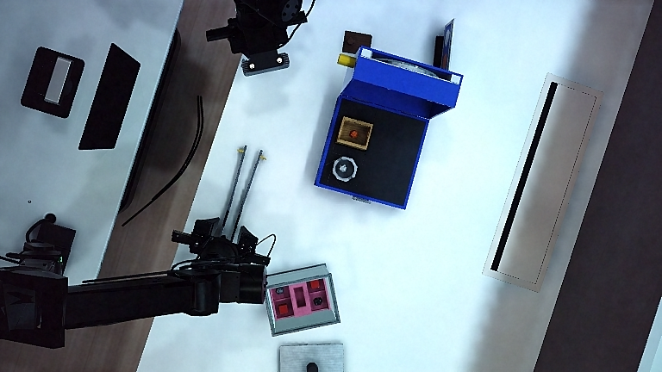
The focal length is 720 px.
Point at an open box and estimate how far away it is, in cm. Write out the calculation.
Position in the image: (351, 124)
Opposite edges: (338, 129), (369, 137)
Span in pixels = √((369 - 338)² + (137 - 129)²) = 32 px
Real span ≈ 5.6 cm
Distance from the camera = focal length × real span / span in pixels = 720 × 5.6 / 32 = 126.0 cm
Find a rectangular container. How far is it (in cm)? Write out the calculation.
Position in the image: (309, 273)
Opposite edges: (266, 306), (335, 292)
Span in pixels = √((335 - 266)² + (306 - 292)²) = 70 px
Real span ≈ 11.6 cm
Distance from the camera = focal length × real span / span in pixels = 720 × 11.6 / 70 = 119.3 cm
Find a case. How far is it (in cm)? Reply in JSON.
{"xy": [431, 99], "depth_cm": 111.7}
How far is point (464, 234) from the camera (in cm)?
134.5
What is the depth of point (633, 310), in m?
1.079
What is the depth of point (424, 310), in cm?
134.0
